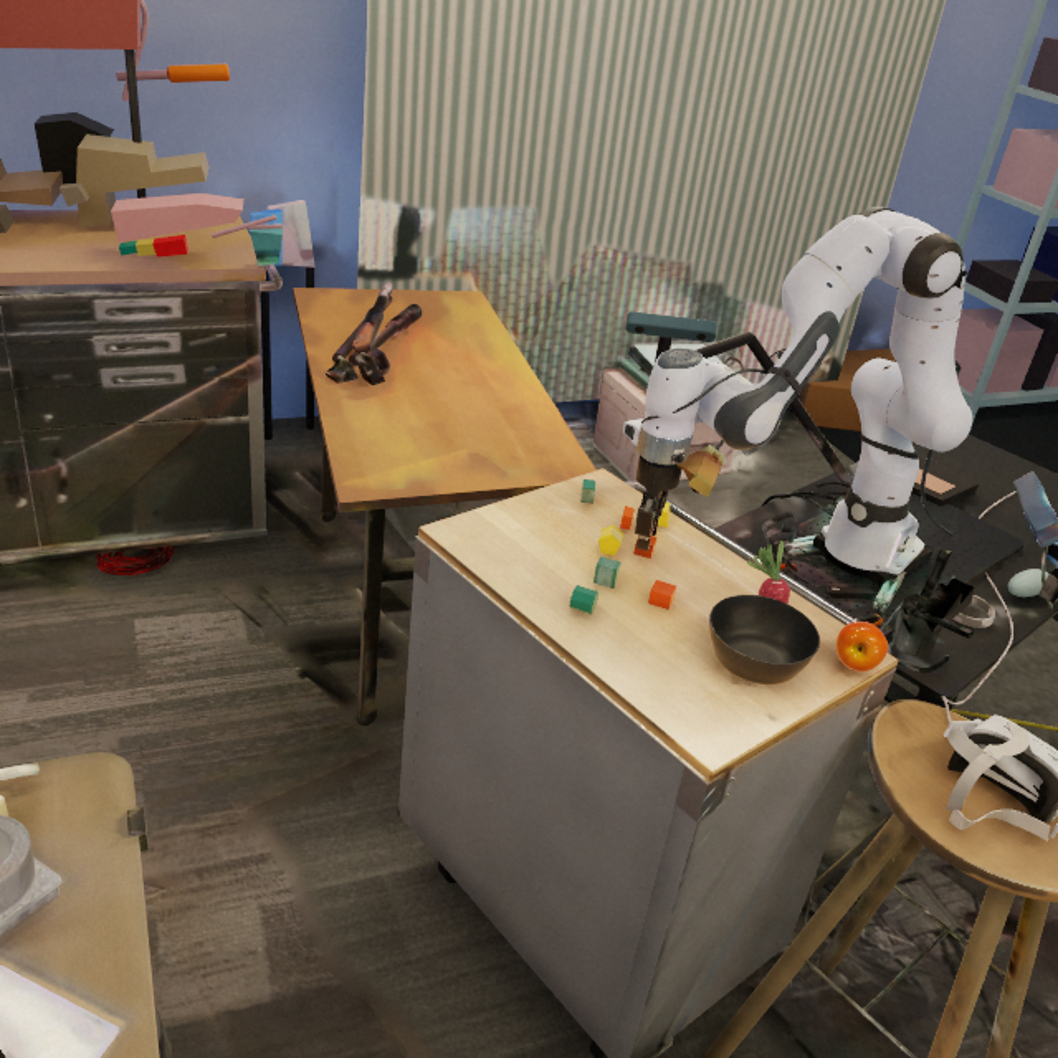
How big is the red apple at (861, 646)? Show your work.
True size ≈ 7.6 cm
Edge pixels: (836, 646), (887, 646)
Size in the image = 887 - 836 = 51 px
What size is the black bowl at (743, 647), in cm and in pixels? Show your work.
True size ≈ 17.4 cm
Edge pixels: (710, 639), (819, 639)
Size in the image = 819 - 710 = 109 px
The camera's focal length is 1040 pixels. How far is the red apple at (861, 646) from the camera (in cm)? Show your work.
Depth = focal length · true size / size in the image = 1040 · 7.6 / 51 = 155.0 cm
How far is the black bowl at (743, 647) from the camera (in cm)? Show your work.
Depth = focal length · true size / size in the image = 1040 · 17.4 / 109 = 166.0 cm
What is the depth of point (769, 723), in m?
1.51
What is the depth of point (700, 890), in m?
1.60
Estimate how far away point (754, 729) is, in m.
1.49
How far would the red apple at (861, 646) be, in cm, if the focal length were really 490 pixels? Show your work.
Depth = focal length · true size / size in the image = 490 · 7.6 / 51 = 73.0 cm
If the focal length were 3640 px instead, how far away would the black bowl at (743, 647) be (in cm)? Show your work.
Depth = focal length · true size / size in the image = 3640 · 17.4 / 109 = 581.1 cm
